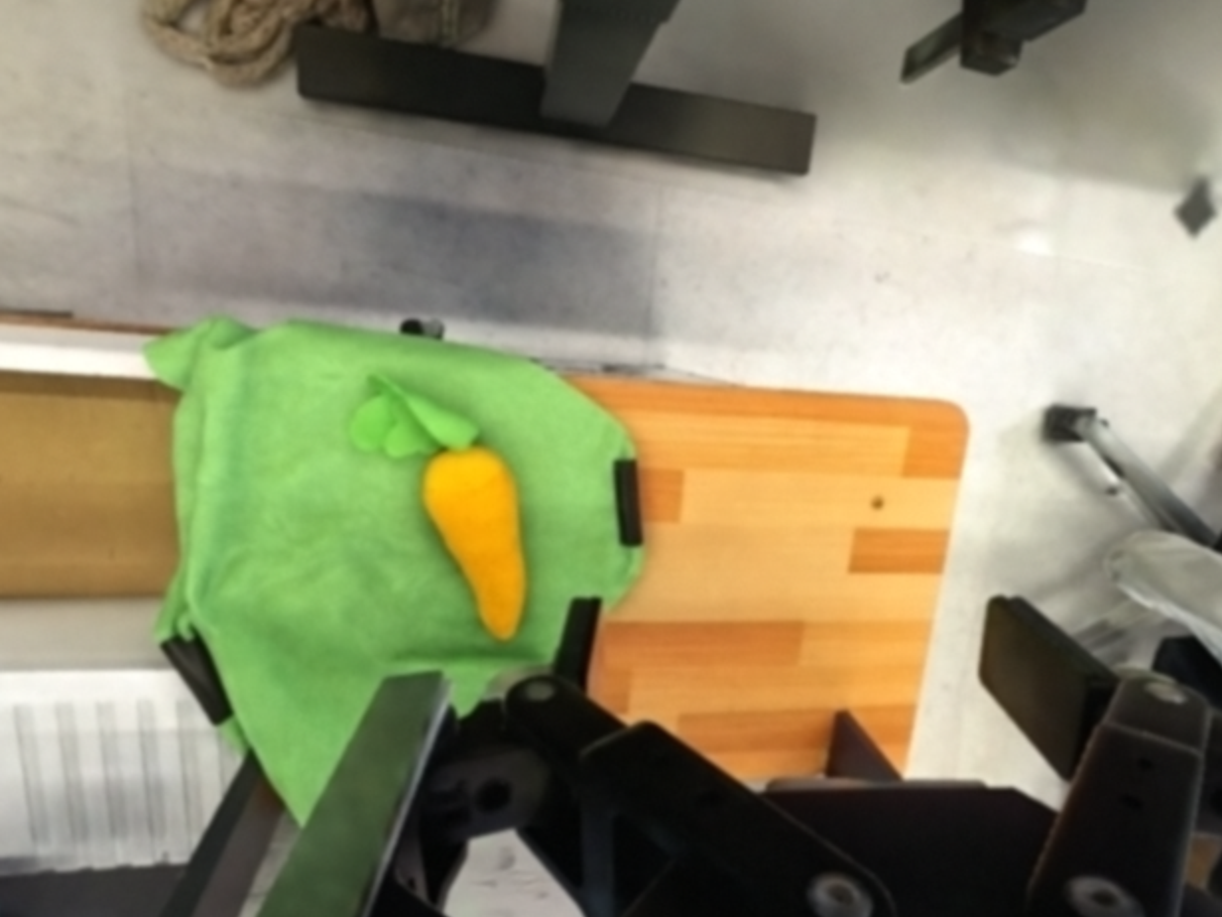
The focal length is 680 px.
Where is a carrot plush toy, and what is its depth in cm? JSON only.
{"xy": [459, 477], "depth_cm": 31.6}
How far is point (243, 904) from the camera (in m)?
0.317
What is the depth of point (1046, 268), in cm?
101.3
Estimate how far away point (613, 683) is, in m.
0.401
